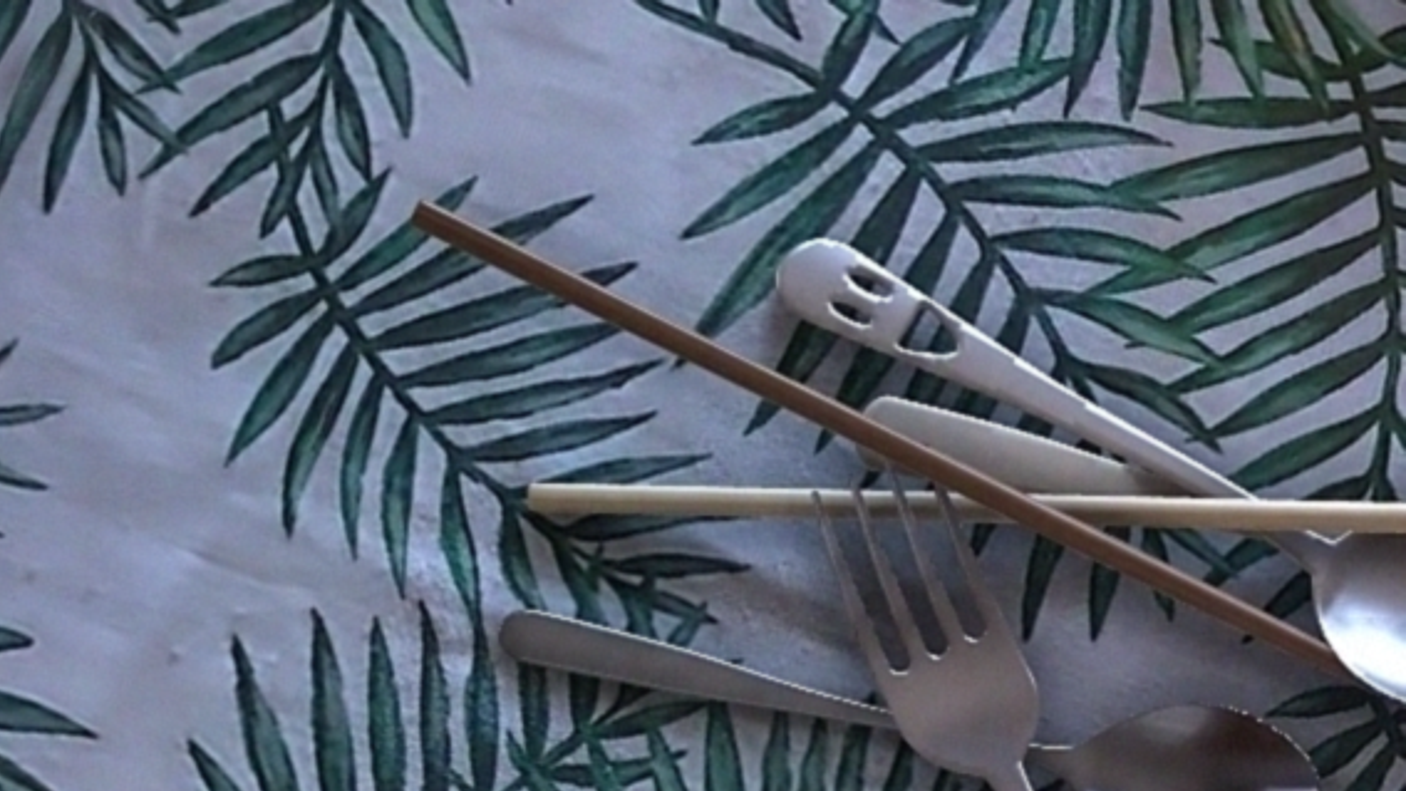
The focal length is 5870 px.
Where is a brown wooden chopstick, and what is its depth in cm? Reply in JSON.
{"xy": [1221, 603], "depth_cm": 109.8}
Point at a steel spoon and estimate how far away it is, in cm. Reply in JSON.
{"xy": [1012, 385], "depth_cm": 111.9}
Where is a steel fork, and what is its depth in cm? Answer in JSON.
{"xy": [998, 720], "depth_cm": 110.2}
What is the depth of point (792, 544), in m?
1.118
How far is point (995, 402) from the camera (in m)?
1.126
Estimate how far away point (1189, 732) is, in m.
1.103
